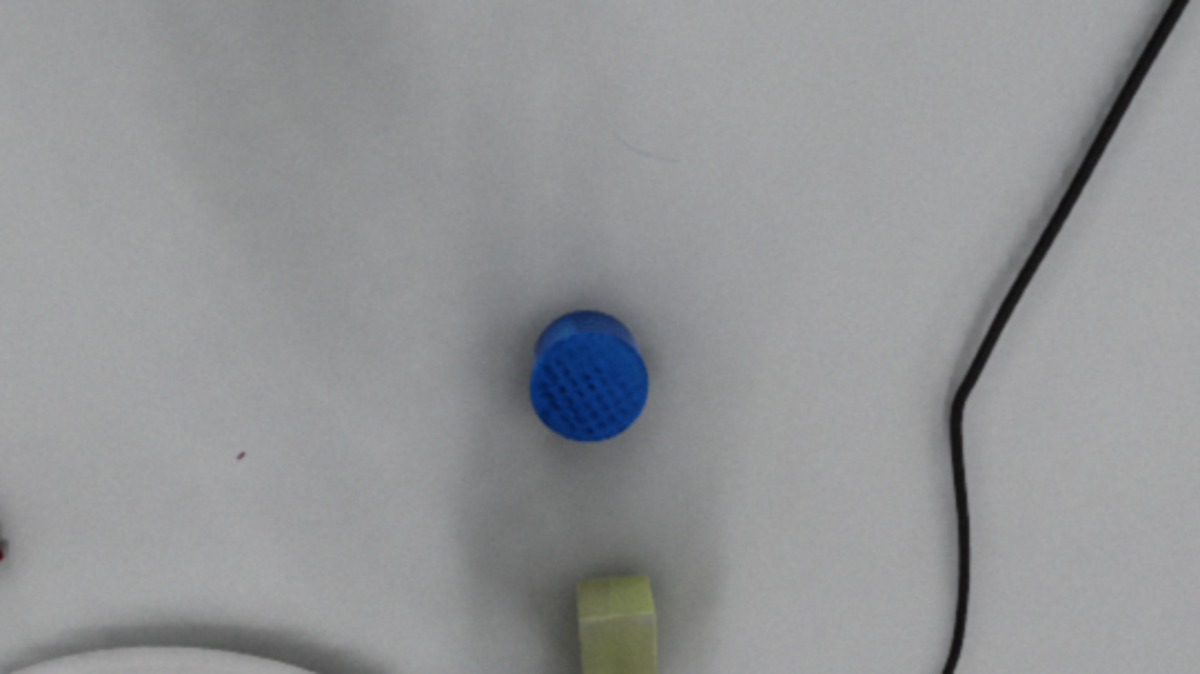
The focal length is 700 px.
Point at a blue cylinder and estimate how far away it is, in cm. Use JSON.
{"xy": [577, 366], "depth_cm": 15.4}
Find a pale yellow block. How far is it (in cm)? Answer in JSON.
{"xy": [622, 619], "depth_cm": 18.4}
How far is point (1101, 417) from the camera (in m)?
0.196
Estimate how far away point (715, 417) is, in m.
0.185
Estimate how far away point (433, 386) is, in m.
0.175
